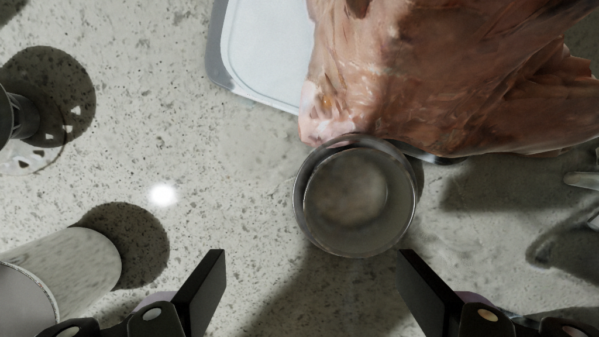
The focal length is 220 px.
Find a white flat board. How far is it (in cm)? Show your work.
Position in the image: (255, 46)
Edge pixels: (206, 42), (308, 59)
Apparent size = sqrt((308 - 206)**2 + (59 - 42)**2) = 103 px
Real size ~ 10.4 cm
Depth = focal length * real size / apparent size = 220 * 10.4 / 103 = 22.2 cm
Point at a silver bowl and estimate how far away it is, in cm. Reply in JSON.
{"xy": [354, 200], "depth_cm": 25.6}
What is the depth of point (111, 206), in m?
0.249
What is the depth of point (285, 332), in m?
0.281
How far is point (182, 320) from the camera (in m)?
0.072
